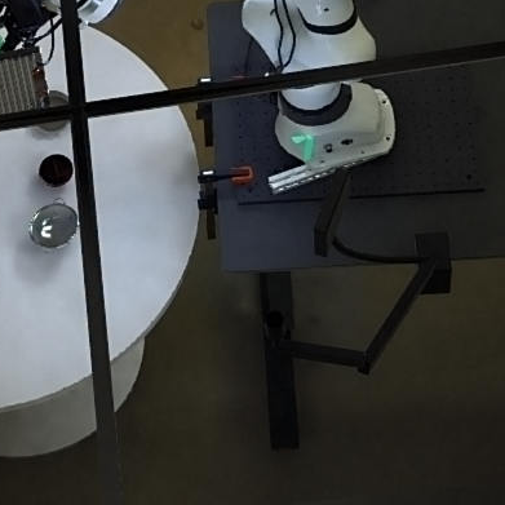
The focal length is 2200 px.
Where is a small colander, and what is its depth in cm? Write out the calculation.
Position in the image: (47, 233)
Edge pixels: (36, 243), (72, 208)
Apparent size = √((72 - 36)² + (243 - 208)²) = 50 px
Actual size ≈ 9.8 cm
Depth = focal length · actual size / apparent size = 2200 · 9.8 / 50 = 431.2 cm
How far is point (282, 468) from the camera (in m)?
4.810
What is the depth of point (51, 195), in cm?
442.7
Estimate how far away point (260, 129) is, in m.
4.222
